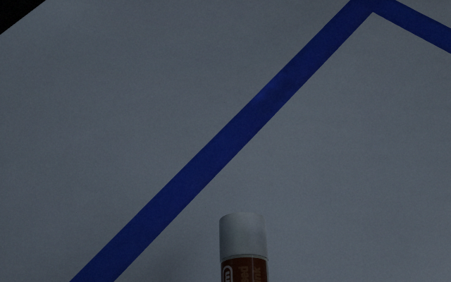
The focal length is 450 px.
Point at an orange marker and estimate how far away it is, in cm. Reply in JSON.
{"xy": [250, 230], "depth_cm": 16.0}
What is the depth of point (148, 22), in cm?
41.7
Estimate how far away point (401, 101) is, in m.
0.350
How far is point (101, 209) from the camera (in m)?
0.333
